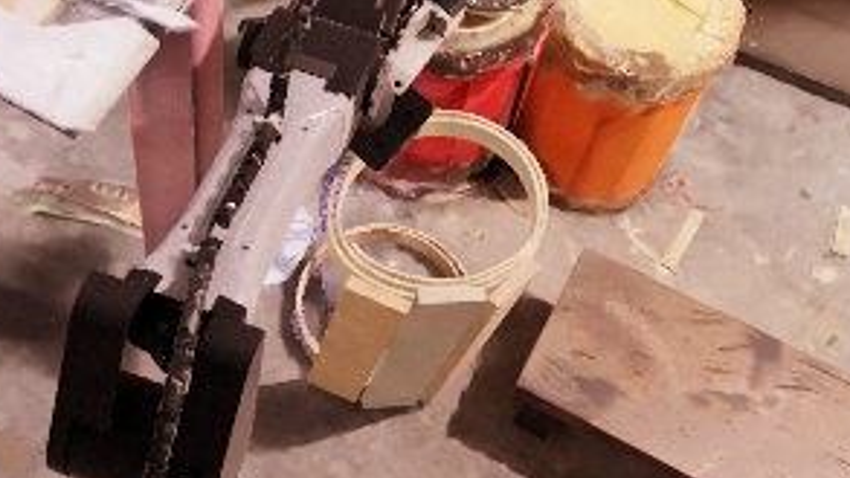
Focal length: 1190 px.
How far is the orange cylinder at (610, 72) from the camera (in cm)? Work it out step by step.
True size ≈ 15.7 cm
Edge pixels: (540, 52), (698, 98)
Size in pixels = √((698 − 540)² + (98 − 52)²) = 165 px
Distance = focal length × true size ÷ size in pixels = 1190 × 15.7 ÷ 165 = 113.2 cm
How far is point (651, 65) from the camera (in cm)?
108.4
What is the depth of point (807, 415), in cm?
106.8
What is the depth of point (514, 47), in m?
1.083
